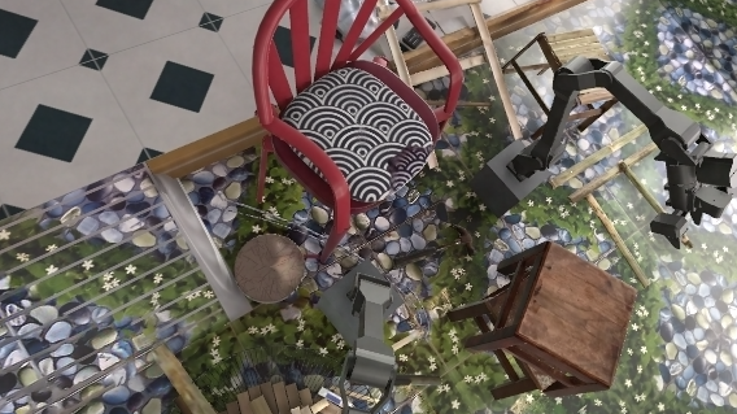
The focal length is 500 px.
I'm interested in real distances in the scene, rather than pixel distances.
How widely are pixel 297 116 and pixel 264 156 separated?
132 mm

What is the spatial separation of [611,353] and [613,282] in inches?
6.09

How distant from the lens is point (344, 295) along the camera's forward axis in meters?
1.181

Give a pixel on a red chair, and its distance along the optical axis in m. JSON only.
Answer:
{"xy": [376, 68], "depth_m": 1.243}

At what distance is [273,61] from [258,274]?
547 mm

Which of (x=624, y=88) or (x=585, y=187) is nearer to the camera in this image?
(x=624, y=88)

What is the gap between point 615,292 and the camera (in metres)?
1.062

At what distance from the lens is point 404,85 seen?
4.069 ft

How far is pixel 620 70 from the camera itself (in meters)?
0.993

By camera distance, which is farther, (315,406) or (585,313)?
(315,406)

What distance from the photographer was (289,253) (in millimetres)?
1317

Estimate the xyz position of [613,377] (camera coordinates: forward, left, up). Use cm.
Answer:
(99.1, -49.7, -34.6)

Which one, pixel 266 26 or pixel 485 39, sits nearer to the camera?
pixel 266 26

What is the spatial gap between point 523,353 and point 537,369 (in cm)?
5.4

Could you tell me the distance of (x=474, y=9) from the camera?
1559 millimetres

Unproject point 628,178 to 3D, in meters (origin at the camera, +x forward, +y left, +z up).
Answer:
(1.623, -0.860, 0.095)

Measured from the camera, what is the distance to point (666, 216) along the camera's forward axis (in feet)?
3.338

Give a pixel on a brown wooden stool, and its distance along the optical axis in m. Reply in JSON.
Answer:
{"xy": [554, 323], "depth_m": 1.010}

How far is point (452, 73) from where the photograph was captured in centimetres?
112.5
